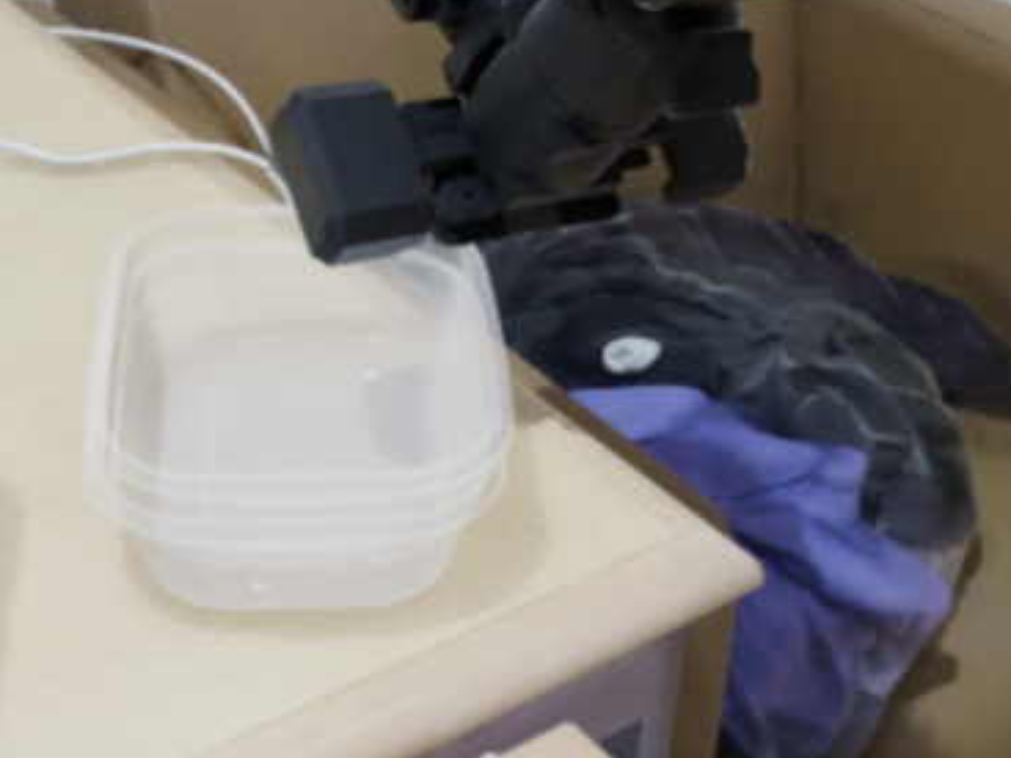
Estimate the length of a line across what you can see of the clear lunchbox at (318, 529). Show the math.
Actual span ≈ 11.9 cm
Edge pixels: (118, 525), (459, 532)
Apparent span = √((459 - 118)² + (532 - 525)²) = 341 px
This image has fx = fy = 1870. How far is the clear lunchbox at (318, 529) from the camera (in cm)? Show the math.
Distance from the camera = focal length · actual span / apparent span = 1870 · 11.9 / 341 = 65.3 cm
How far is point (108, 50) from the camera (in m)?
1.265
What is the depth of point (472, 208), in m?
0.692
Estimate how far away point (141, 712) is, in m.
0.644
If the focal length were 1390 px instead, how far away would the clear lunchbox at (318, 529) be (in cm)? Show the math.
Distance from the camera = focal length · actual span / apparent span = 1390 · 11.9 / 341 = 48.5 cm
